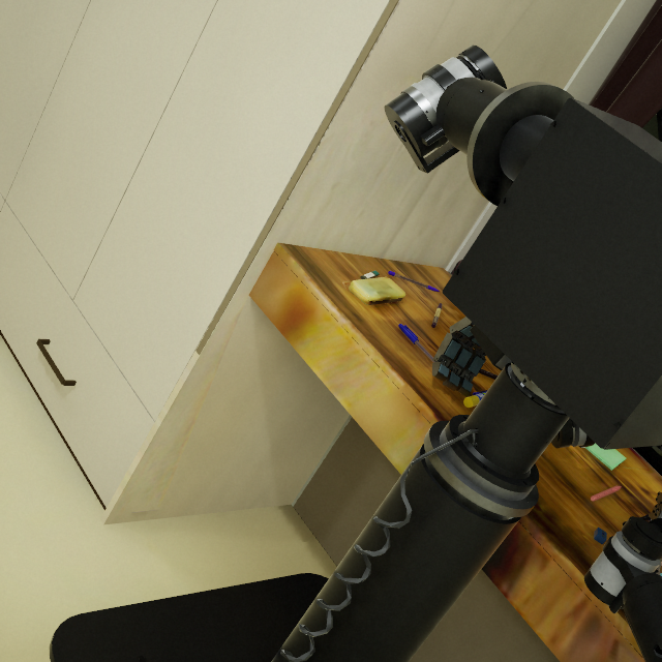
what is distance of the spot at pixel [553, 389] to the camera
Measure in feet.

3.8 ft.

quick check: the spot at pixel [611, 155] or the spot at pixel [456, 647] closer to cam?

The spot at pixel [611, 155].

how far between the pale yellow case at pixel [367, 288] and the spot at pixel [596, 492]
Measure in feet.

1.9 ft.

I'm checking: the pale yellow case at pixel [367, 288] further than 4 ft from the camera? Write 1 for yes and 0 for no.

1

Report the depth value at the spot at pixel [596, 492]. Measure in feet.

6.0 ft.

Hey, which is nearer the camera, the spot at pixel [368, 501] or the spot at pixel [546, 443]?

The spot at pixel [546, 443].

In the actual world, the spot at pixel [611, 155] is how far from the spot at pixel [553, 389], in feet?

0.9 ft.

